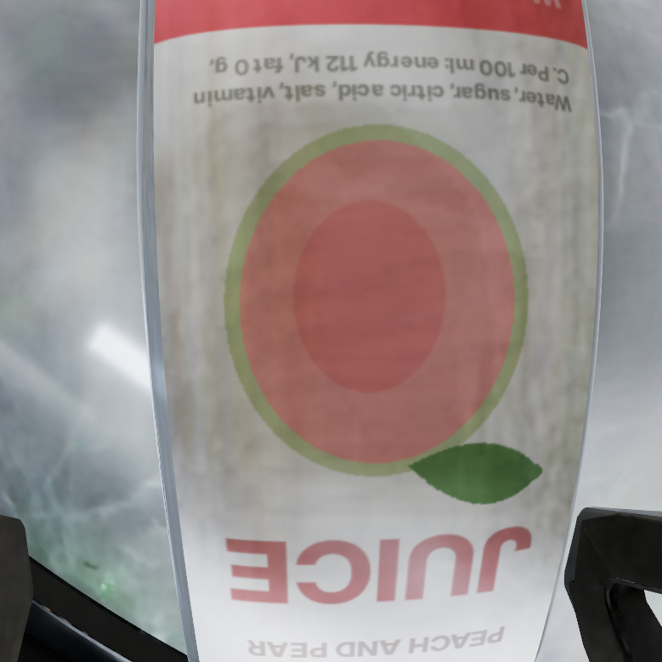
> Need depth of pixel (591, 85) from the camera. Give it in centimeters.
Around 5.1 cm.
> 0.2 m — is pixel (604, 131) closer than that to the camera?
Yes.
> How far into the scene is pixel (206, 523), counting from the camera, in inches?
Around 2.2 in.
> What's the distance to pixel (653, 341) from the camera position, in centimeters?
Around 11.2 cm.
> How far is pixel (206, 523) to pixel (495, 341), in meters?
Around 0.036 m.
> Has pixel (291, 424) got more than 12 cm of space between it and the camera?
No.
